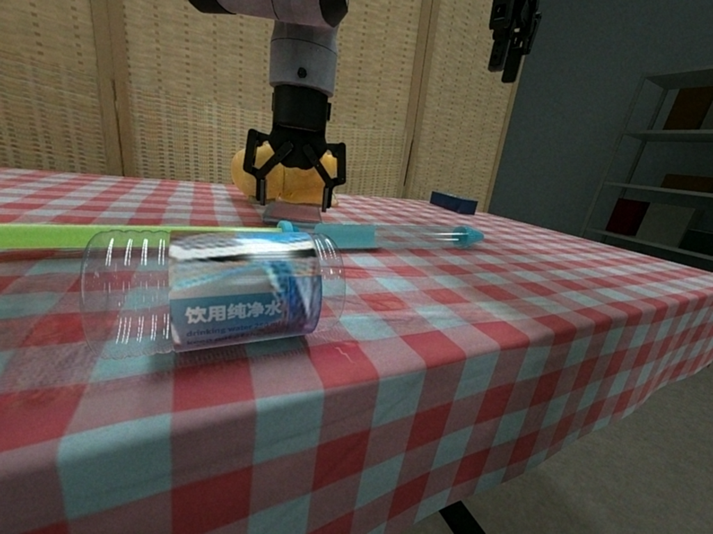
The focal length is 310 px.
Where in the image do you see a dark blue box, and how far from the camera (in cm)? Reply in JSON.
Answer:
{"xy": [436, 197], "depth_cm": 93.4}

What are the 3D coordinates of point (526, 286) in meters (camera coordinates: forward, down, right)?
(0.323, 0.020, 0.179)

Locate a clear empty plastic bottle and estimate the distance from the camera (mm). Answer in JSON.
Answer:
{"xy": [140, 280], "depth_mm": 120}

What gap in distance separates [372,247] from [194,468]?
27.7 centimetres

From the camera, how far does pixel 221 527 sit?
0.137m

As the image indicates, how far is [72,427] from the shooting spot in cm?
10.8

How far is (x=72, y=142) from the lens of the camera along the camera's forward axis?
0.727 meters

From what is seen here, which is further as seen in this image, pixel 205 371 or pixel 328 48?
pixel 328 48

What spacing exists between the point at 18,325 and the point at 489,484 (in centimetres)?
34.2

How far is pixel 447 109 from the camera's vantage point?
3.410 ft

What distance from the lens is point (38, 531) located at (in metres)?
0.103

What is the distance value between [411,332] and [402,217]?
1.505ft

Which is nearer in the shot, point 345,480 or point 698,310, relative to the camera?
point 345,480

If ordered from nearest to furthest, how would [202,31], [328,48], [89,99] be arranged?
[328,48]
[89,99]
[202,31]

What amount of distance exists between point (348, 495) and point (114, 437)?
126 mm

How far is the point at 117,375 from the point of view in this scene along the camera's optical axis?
0.434 ft

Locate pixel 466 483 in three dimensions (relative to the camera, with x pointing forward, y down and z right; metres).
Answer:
(0.246, 0.175, 0.088)

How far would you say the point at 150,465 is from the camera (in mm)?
113

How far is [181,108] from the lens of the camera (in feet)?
2.675
